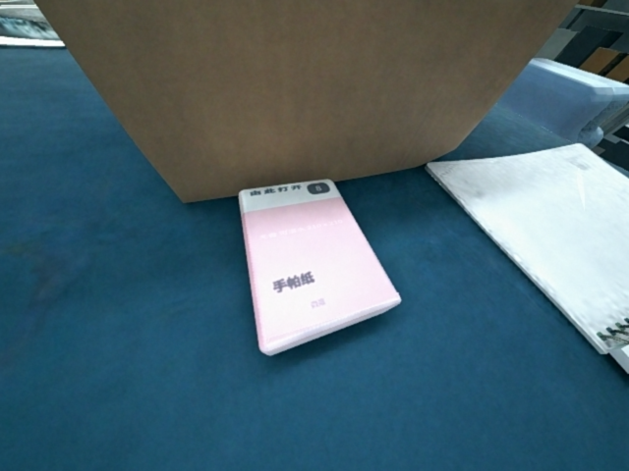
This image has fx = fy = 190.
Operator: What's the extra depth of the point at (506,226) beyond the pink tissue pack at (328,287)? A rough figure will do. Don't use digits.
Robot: six centimetres
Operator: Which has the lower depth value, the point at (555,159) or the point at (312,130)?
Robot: the point at (312,130)
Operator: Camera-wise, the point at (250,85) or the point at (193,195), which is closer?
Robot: the point at (250,85)
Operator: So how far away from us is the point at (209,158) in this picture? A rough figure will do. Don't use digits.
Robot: nine centimetres
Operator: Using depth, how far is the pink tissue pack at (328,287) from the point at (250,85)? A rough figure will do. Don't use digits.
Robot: eight centimetres
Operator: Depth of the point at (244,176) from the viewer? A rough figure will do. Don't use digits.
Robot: eleven centimetres
